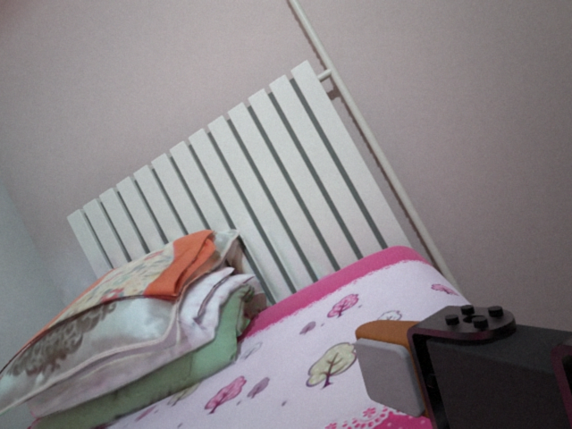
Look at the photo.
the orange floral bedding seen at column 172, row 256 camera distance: 34.4 inches.
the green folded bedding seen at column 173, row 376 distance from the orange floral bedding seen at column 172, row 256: 11.6 inches.
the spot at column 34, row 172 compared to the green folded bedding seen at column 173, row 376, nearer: The green folded bedding seen at column 173, row 376.
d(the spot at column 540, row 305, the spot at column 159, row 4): 64.8 inches.
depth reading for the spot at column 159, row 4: 48.5 inches.
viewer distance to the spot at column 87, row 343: 26.5 inches.
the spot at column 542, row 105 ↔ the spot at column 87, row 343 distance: 52.9 inches.
